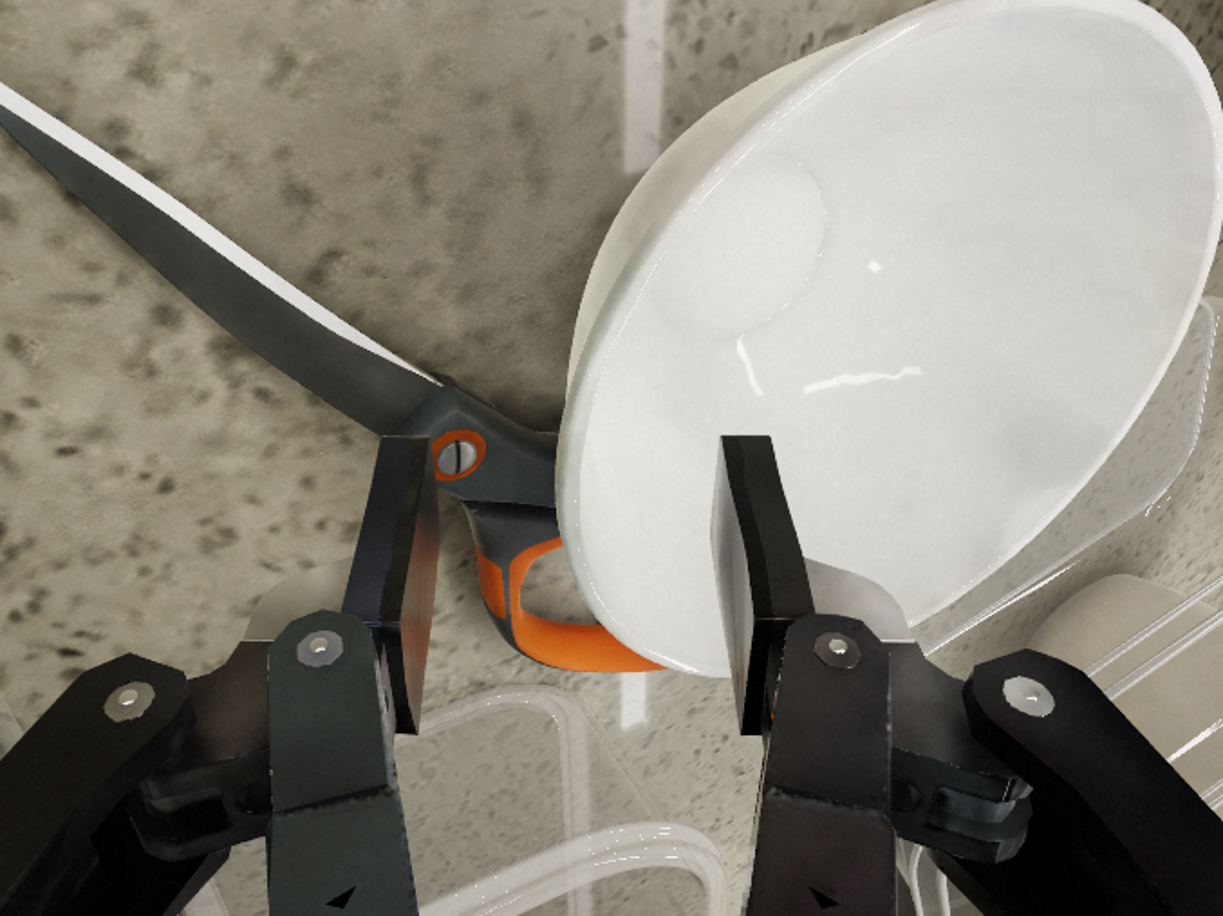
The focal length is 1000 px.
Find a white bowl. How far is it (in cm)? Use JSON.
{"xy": [998, 203], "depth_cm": 19.5}
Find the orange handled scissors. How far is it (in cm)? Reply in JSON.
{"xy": [490, 461], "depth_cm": 19.4}
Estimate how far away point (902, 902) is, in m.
0.86
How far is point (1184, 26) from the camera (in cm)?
23.4
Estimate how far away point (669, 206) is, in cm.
12.5
